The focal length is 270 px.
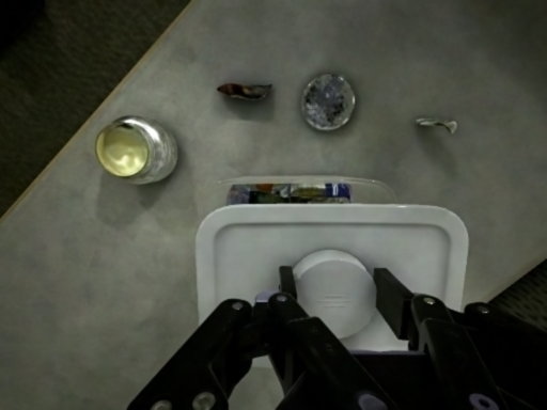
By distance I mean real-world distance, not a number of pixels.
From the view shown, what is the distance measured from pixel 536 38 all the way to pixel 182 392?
0.484 meters

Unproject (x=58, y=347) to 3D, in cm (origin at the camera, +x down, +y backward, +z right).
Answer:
(21.5, -41.0, -32.5)

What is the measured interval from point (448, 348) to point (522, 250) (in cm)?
40.5

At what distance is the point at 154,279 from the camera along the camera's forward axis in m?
0.387

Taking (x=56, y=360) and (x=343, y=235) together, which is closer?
(x=343, y=235)

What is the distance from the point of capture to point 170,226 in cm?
37.2

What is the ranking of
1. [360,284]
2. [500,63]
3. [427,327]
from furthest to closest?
1. [500,63]
2. [360,284]
3. [427,327]

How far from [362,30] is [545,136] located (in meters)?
0.264

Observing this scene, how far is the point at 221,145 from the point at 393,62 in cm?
23.4

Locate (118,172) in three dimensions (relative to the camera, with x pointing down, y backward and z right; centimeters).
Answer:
(-3.7, -31.1, -17.8)

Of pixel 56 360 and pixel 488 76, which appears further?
pixel 56 360

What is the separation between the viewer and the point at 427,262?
16.4cm

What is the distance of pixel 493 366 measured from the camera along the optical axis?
109mm

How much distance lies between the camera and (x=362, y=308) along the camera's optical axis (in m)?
0.156

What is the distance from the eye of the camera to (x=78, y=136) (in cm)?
35.4

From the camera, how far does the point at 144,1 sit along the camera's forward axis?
2.383ft

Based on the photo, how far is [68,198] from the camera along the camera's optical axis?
36.9 centimetres
